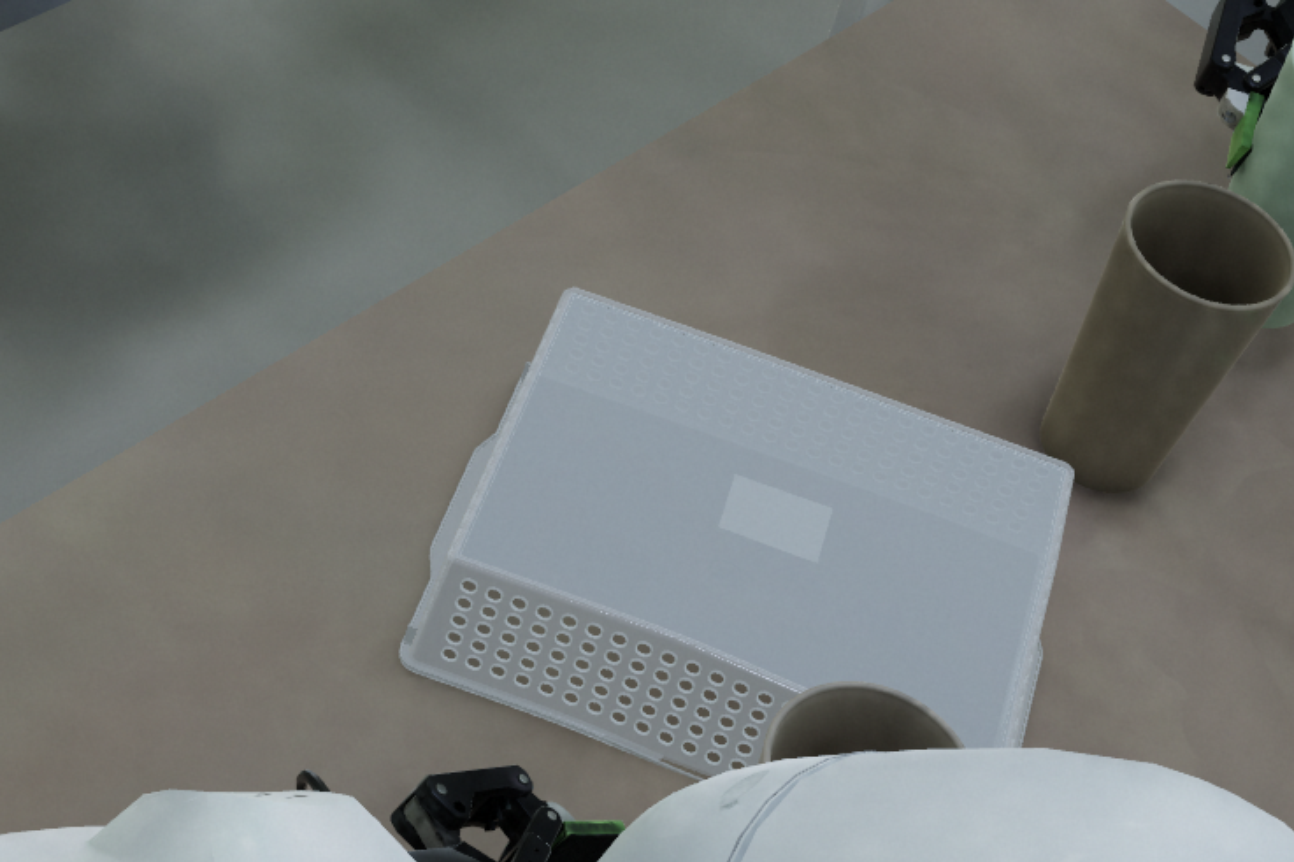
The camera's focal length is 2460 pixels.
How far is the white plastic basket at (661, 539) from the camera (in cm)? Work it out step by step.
True size ≈ 27.9 cm
Opposite edges: (465, 470), (1037, 677)
Apparent size = √((1037 − 465)² + (677 − 470)²) = 608 px
Depth = focal length × true size ÷ apparent size = 2460 × 27.9 ÷ 608 = 112.9 cm
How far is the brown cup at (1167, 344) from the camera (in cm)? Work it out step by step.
True size ≈ 7.8 cm
Opposite edges: (1095, 291), (1219, 383)
Apparent size = √((1219 − 1095)² + (383 − 291)²) = 154 px
Depth = focal length × true size ÷ apparent size = 2460 × 7.8 ÷ 154 = 124.6 cm
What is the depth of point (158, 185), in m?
2.578
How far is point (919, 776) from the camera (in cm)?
52.1
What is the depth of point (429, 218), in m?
2.622
